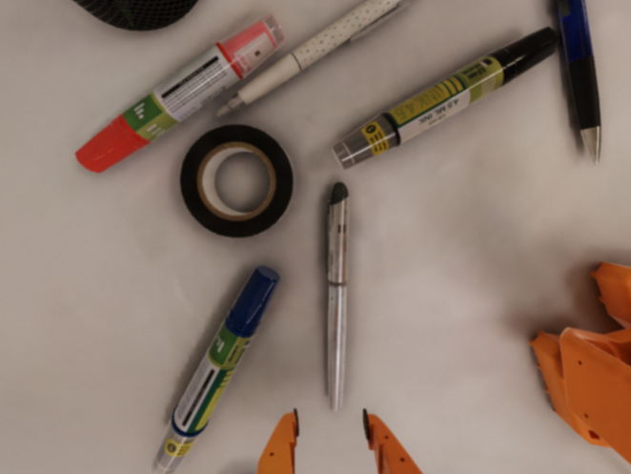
what move, relative to the hand itself, reaches the blue marker at [182, 418]
[meters] left: 0.083, down: 0.019, forward: 0.020
From the fingertips, how would one move along the gripper's axes to arrive at the black marker at [478, 75], in meters? right: 0.074, up: 0.166, forward: 0.019
What's the z-distance of the red marker at [182, 87] from the camera, in meters? Digits only. 0.135
What side-to-side motion aligns the claw with the red marker at [182, 87], in meters? left: 0.079
how far in front of the tool tip is the black tape at [213, 210], along the approach
[meters] Digits only. 0.023
Does the silver pen at [337, 338] lie closer than 0.07 m to the tips of the claw? Answer yes or no. Yes.
